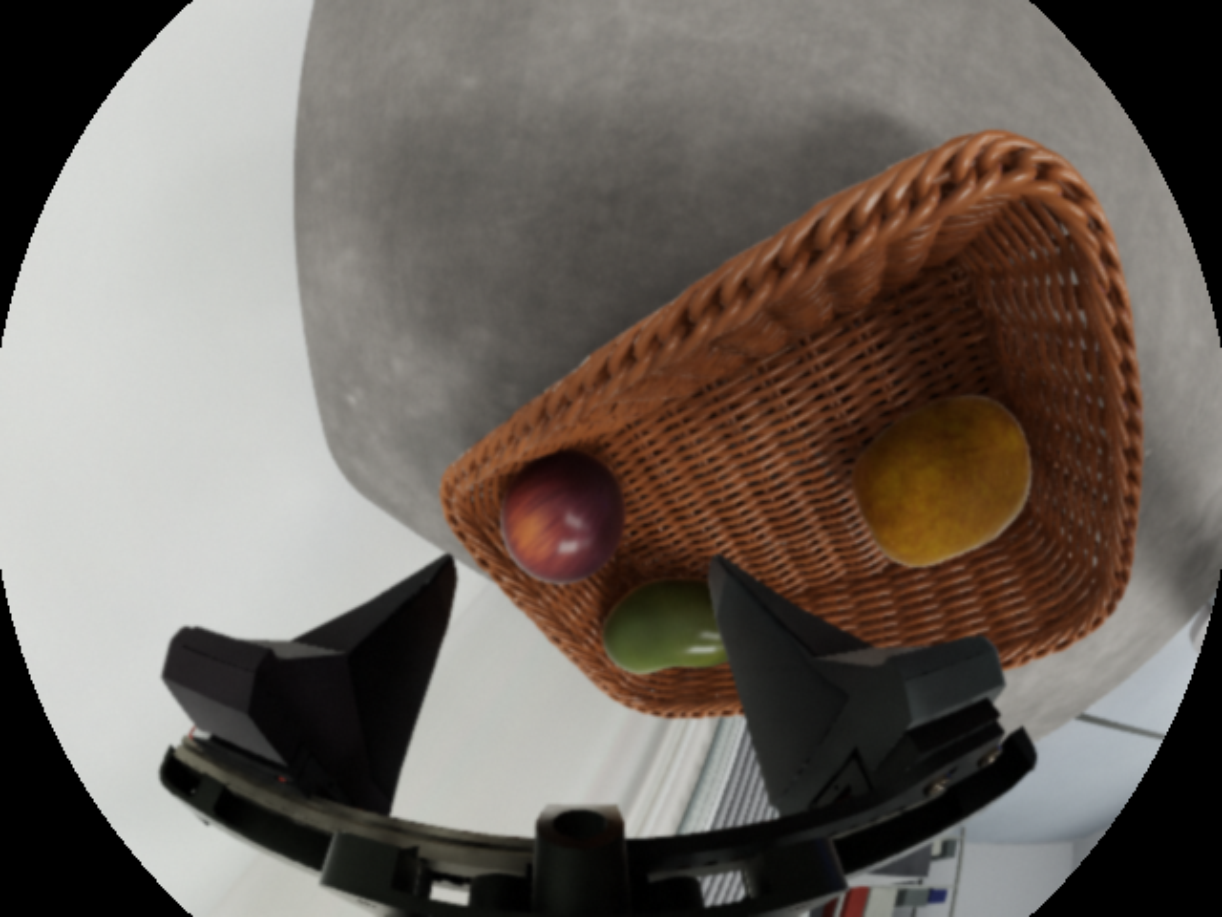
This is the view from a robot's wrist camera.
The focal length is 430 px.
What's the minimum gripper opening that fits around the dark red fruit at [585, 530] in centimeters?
6.1 cm

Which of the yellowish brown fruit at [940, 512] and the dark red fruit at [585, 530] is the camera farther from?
the dark red fruit

